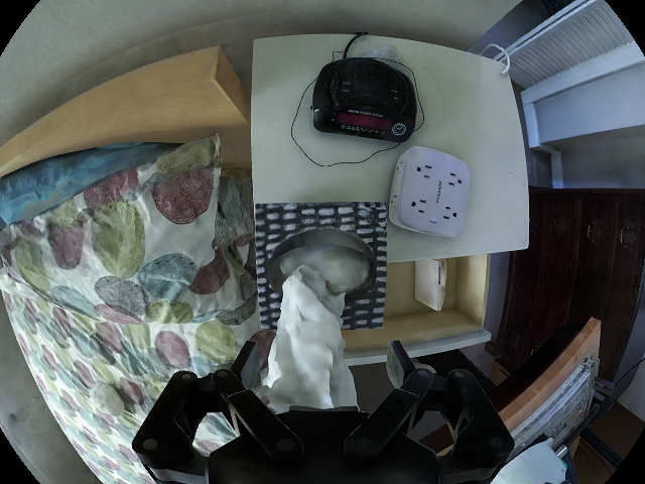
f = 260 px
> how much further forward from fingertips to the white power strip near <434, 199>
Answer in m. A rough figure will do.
approx. 0.15 m
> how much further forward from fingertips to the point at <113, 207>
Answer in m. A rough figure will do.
approx. 0.17 m
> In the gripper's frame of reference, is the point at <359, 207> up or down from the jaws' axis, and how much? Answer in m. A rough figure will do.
up: 0.10 m
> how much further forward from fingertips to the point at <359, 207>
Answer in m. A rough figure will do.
approx. 0.05 m
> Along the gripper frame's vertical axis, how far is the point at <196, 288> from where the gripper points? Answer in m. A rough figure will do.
down: 0.06 m
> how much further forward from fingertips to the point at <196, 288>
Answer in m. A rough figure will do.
approx. 0.31 m
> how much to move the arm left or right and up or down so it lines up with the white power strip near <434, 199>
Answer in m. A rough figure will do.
right: 0.14 m / up: 0.11 m
